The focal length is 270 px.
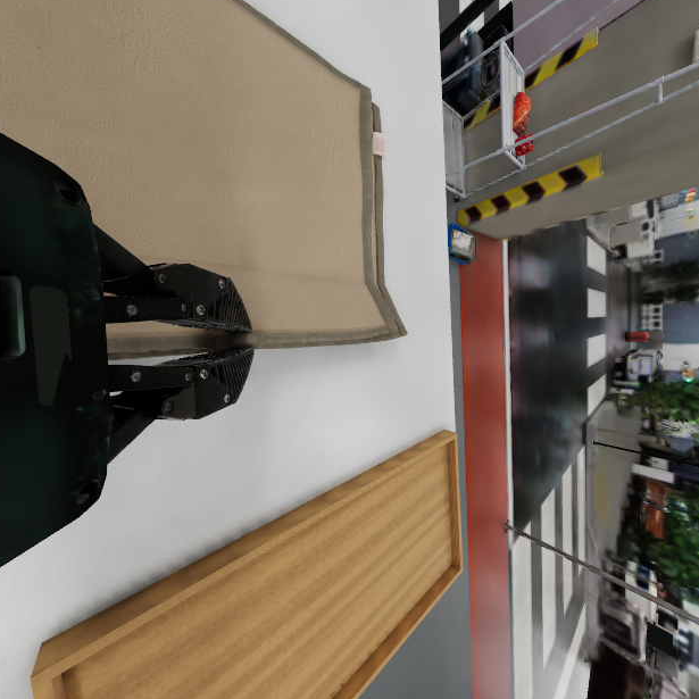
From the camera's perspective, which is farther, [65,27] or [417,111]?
[417,111]

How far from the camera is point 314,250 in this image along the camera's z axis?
0.981 ft

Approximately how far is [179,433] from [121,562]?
10.0 cm

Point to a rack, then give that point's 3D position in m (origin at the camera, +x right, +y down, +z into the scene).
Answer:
[507, 107], at (0.850, -1.302, 1.404)

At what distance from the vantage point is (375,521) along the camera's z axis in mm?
372

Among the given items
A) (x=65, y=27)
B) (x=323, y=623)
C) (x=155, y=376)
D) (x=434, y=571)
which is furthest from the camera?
(x=434, y=571)

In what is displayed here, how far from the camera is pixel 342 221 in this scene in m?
0.323

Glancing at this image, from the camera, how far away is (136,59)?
20.3cm

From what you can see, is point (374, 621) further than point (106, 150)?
Yes

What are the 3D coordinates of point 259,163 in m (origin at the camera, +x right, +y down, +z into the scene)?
(-0.088, -0.184, 0.261)

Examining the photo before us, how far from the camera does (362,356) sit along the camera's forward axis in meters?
0.360

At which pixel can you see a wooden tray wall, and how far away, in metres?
(175, 584), 0.222 metres

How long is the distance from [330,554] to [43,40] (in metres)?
0.505

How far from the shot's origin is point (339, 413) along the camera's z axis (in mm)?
339

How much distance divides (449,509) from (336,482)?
0.278 meters

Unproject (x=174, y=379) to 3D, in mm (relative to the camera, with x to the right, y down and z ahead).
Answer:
(-70, 12, 108)

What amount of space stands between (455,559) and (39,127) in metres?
0.731

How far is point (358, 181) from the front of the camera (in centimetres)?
33.6

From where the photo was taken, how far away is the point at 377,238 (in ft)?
1.200
